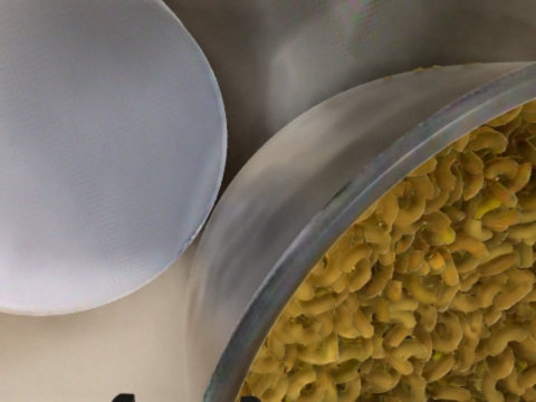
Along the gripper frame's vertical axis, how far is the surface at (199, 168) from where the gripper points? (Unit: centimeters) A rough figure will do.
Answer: up by 1 cm
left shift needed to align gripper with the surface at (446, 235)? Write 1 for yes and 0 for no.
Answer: 0
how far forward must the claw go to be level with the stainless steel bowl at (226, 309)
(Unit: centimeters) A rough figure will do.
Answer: 5 cm
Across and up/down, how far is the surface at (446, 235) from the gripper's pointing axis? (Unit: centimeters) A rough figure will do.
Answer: right by 9 cm; down by 2 cm
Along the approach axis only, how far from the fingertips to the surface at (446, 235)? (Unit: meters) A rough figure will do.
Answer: 0.11 m
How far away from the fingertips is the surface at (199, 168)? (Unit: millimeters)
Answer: 104 mm
